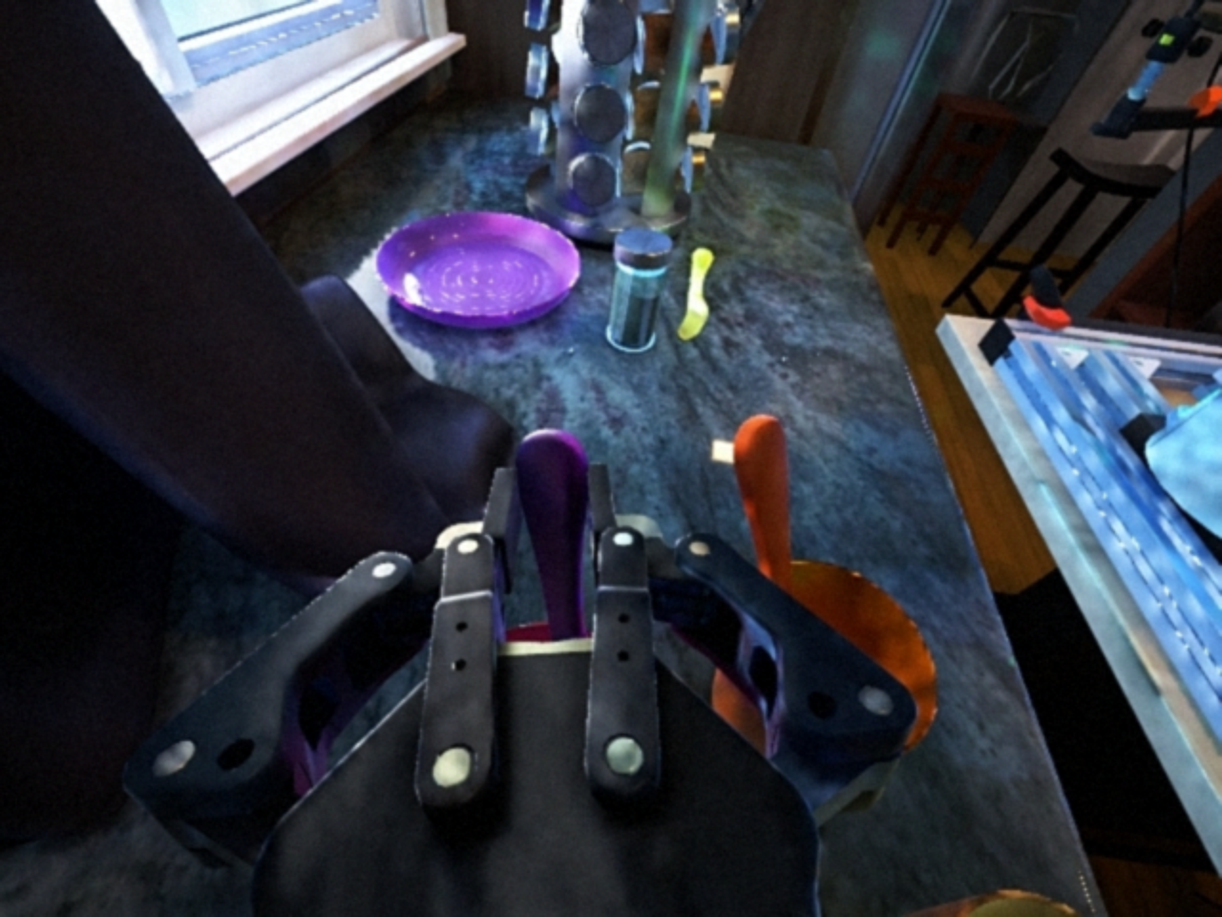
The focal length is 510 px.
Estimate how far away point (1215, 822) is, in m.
0.296
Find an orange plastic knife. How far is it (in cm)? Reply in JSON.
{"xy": [772, 484], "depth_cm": 19.6}
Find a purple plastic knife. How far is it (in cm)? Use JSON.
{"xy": [558, 535], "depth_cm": 17.1}
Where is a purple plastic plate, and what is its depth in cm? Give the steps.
Location: (493, 264)
Endpoints: (376, 270), (579, 270)
Apparent size = 579 - 376 = 203 px
True size ≈ 18.6 cm
Distance from the camera = focal length × true size / apparent size = 510 × 18.6 / 203 = 46.7 cm
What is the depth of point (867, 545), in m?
0.336
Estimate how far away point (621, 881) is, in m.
0.069
